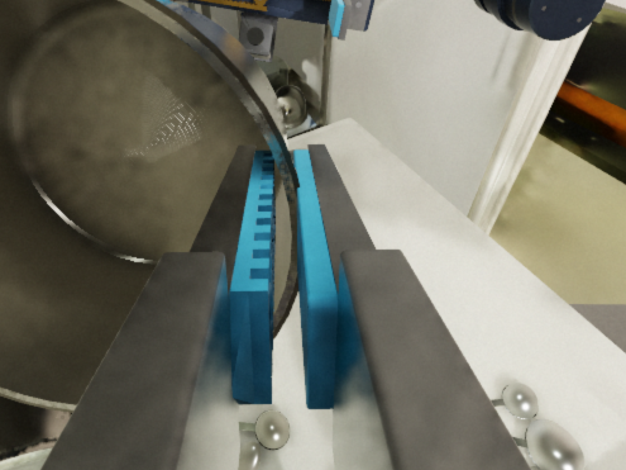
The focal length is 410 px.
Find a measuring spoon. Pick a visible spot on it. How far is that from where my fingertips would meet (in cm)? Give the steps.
Where the fingertips would meet: at (282, 183), depth ~ 8.9 cm
Measuring spoon: at (559, 447), depth ~ 29.5 cm
Ahead = object depth - fingertip depth = 29.5 - 8.9 = 20.6 cm
Right of the fingertips ~ 19.5 cm
Down from the fingertips ~ 18.8 cm
Straight-line distance = sqrt(ahead**2 + right**2 + down**2) = sqrt(20.6**2 + 19.5**2 + 18.8**2) = 34.0 cm
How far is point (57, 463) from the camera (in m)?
0.021
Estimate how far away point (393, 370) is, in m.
0.026
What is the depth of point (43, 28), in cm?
10.4
